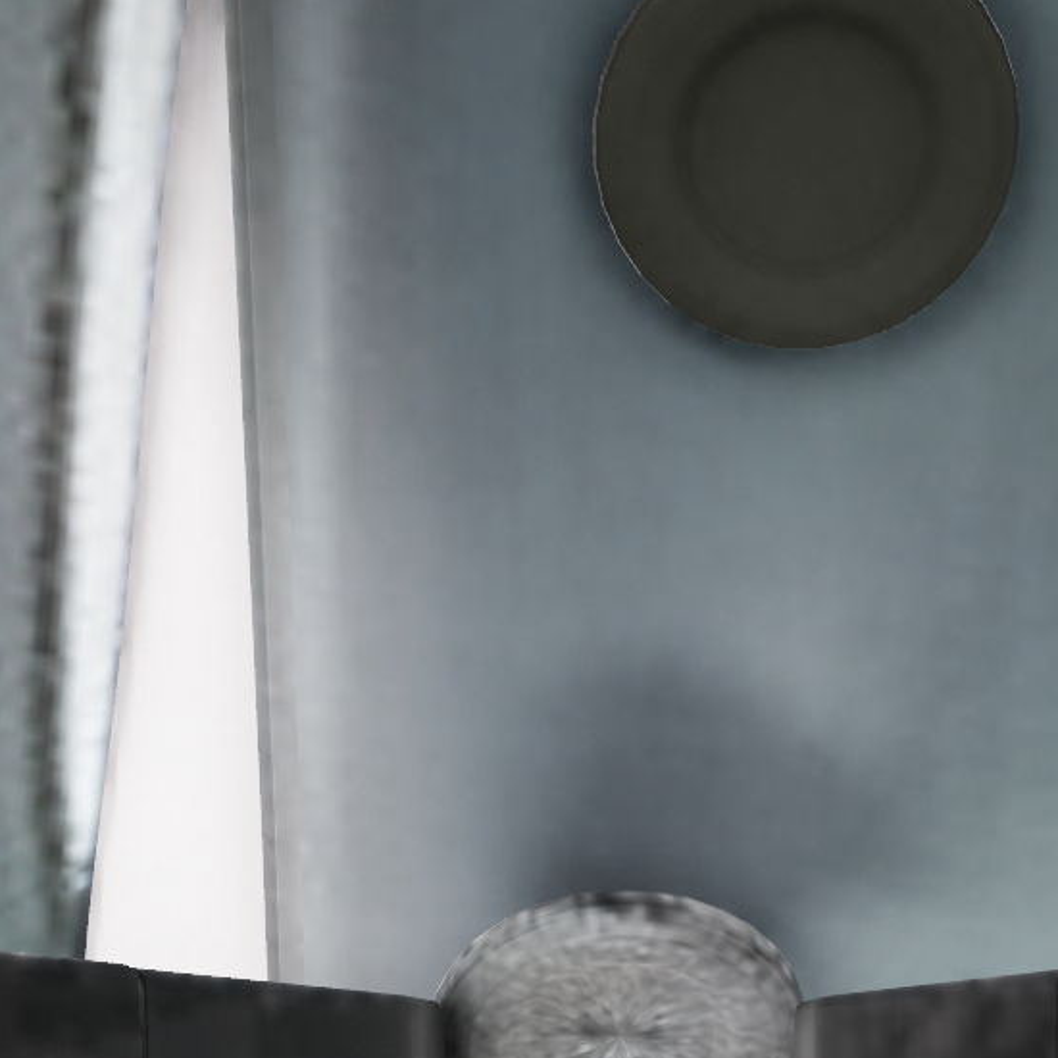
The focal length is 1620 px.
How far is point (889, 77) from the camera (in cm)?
9.3
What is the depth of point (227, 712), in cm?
12.3
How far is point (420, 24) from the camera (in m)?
0.10
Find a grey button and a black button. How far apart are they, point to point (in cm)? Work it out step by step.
Grey button: at (651, 1047), depth: about 10.9 cm
Black button: at (741, 158), depth: about 9.5 cm
Difference in the image plane: about 5.7 cm
Depth difference = 10.9 - 9.5 = 1.4 cm
Straight-line distance = sqrt(difference in the image plane^2 + depth difference^2) = sqrt(5.7^2 + 1.4^2) = 5.9 cm
